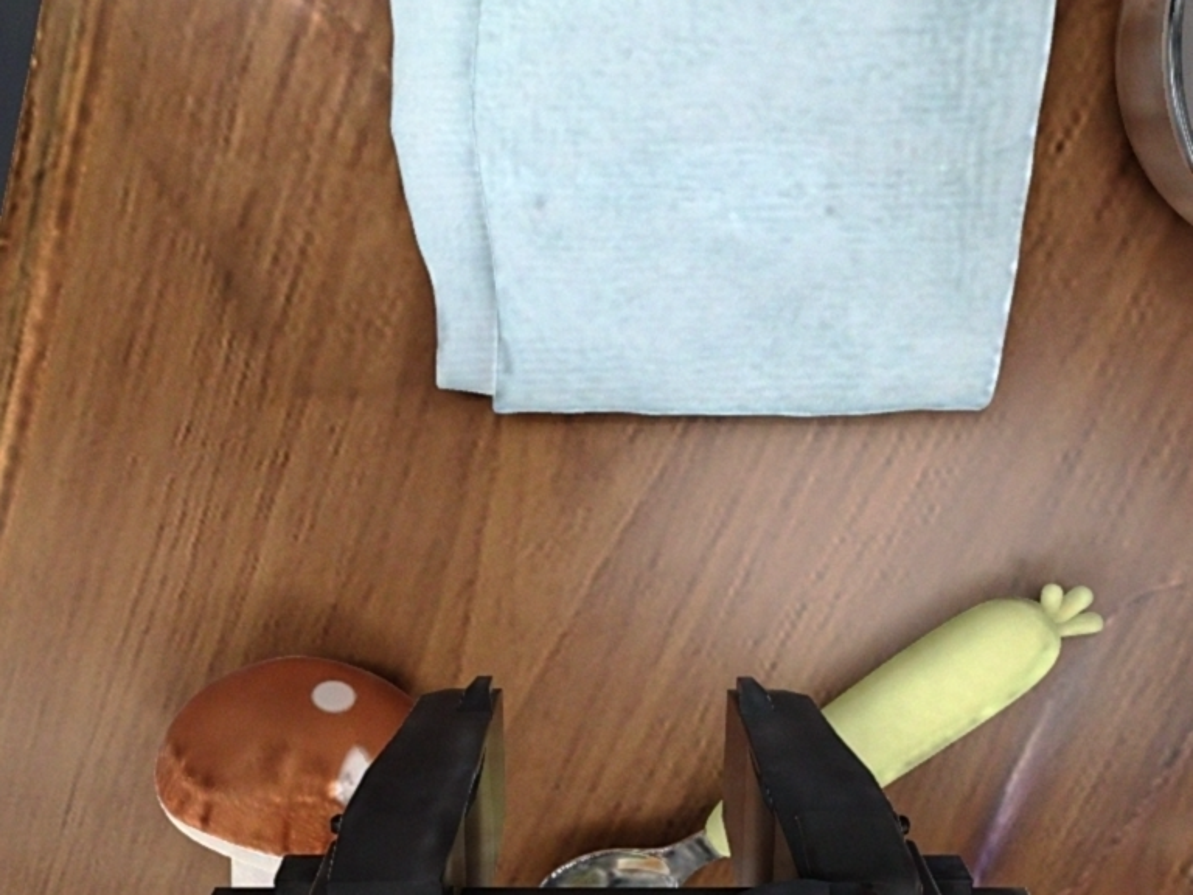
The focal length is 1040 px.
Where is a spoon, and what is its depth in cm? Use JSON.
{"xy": [873, 718], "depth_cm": 22.4}
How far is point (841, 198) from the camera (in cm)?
20.2
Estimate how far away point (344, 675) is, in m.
0.208
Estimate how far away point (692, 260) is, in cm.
20.2
